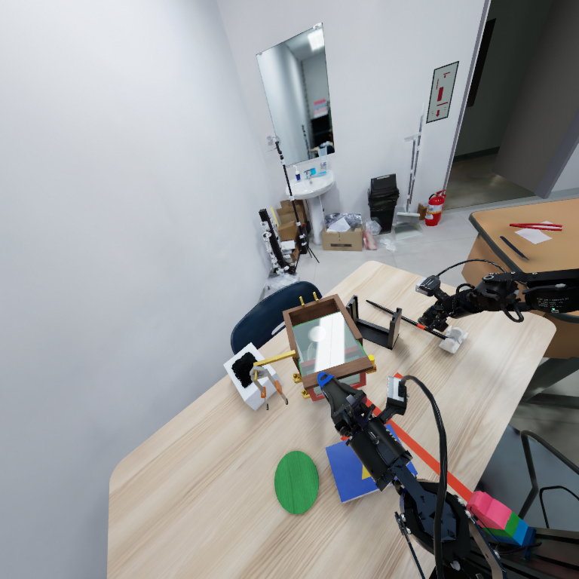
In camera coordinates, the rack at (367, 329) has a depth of 68.4 centimeters.
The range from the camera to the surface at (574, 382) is 98.5 centimeters.
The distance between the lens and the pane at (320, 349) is 40.8 centimeters.
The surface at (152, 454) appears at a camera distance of 57.4 centimeters.
